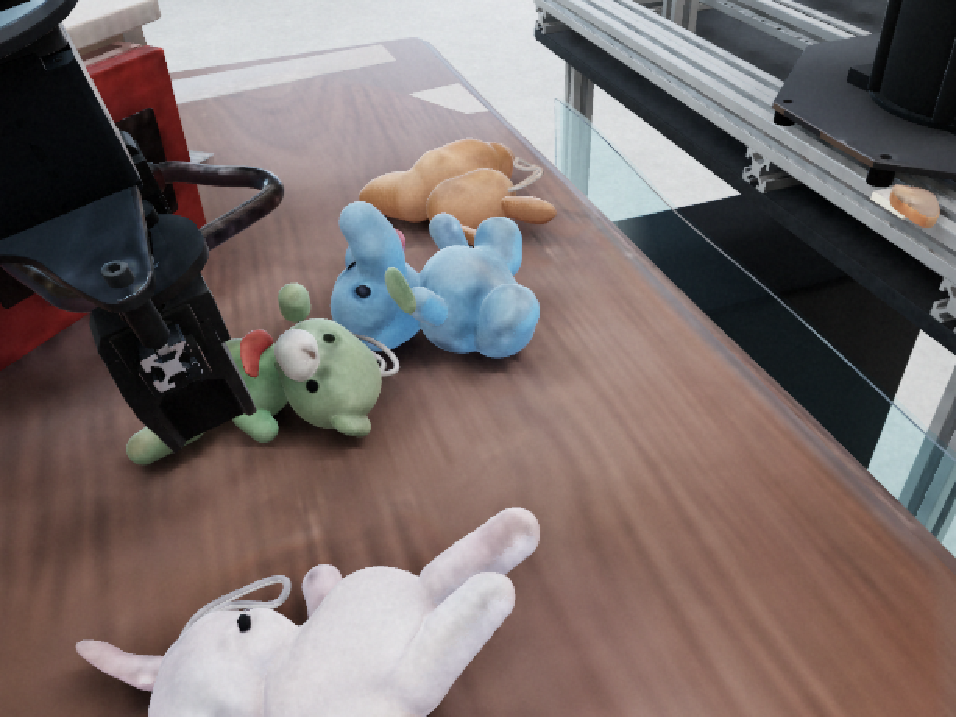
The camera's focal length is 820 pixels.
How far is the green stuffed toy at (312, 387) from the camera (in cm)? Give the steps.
Physical size ≈ 4.9 cm
Endpoints: (243, 337), (370, 429)
Size in the image = √((370 - 243)² + (429 - 337)²) = 157 px
Depth = focal length · physical size / size in the image = 820 · 4.9 / 157 = 25.6 cm
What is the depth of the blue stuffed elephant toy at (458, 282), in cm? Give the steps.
Physical size ≈ 6.7 cm
Endpoints: (341, 271), (529, 290)
Size in the image = √((529 - 341)² + (290 - 271)²) = 189 px
Depth = focal length · physical size / size in the image = 820 · 6.7 / 189 = 29.1 cm
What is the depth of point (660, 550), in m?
0.224
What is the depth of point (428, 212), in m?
0.354
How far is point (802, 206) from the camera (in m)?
0.410
